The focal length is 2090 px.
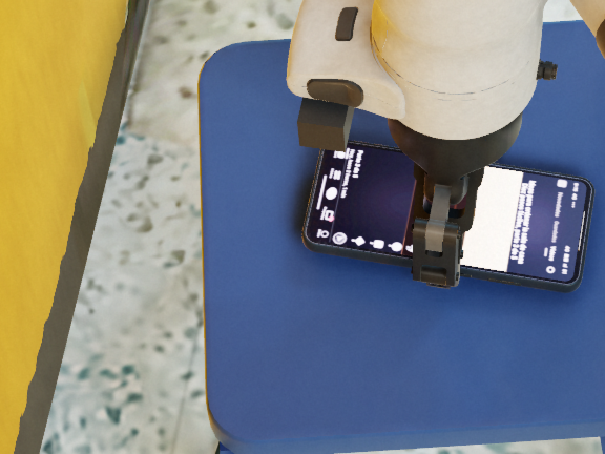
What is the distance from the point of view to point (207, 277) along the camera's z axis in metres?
1.265

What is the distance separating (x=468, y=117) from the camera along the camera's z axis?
1.075m

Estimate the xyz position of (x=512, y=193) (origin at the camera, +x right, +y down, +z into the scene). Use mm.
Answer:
(126, -20, 1258)

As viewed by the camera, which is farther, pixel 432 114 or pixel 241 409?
pixel 241 409

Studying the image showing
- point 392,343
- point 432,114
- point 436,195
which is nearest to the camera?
point 432,114

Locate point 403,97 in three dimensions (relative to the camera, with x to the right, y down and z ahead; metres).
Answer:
(0.052, -0.067, 1.075)

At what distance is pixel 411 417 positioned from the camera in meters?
1.214

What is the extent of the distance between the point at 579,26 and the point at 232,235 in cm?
26.4

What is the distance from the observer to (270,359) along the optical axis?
1.236 m

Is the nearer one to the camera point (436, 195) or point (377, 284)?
point (436, 195)

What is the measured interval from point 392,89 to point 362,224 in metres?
0.191

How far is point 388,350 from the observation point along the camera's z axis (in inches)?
48.63

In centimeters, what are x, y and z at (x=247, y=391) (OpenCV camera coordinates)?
(-3.2, 9.6, 122.7)

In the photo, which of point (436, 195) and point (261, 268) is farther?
point (261, 268)

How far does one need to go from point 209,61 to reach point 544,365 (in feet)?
0.976

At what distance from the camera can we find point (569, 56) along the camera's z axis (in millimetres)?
1327

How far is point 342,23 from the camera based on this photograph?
109.7 cm

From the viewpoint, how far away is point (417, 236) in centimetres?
114.4

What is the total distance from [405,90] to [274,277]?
22.7 centimetres

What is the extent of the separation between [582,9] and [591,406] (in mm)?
287

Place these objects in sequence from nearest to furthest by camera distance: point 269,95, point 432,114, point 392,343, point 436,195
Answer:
point 432,114, point 436,195, point 392,343, point 269,95

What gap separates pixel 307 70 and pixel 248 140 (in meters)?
0.221

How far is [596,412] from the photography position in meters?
1.210
